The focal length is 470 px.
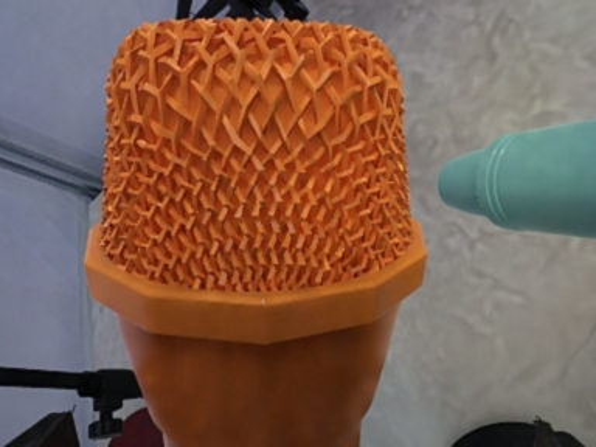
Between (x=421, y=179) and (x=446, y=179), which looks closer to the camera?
(x=446, y=179)

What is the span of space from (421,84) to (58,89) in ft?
1.721

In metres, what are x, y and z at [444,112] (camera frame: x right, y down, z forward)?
(0.123, -0.093, 0.393)

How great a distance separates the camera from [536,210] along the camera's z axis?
12.0 cm

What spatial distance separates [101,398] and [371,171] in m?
0.329

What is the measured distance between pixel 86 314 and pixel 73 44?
374 millimetres

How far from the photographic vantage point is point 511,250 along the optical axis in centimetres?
32.5

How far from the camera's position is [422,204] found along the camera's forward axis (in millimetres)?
380

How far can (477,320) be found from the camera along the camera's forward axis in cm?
32.6

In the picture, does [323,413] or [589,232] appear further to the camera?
[589,232]

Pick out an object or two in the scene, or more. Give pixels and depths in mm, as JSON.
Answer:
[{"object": "orange microphone", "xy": [287, 185], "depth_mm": 50}, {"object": "teal microphone", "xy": [561, 166], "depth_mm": 111}]

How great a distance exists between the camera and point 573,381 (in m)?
0.280

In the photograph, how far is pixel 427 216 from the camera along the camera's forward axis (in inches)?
14.74

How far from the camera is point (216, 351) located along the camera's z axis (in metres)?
0.055

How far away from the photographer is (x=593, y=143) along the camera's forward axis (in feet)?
0.343

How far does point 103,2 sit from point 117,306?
2.156 ft

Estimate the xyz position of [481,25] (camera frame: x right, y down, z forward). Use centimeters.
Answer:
(15.5, -16.7, 39.5)

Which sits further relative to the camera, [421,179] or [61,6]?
[61,6]
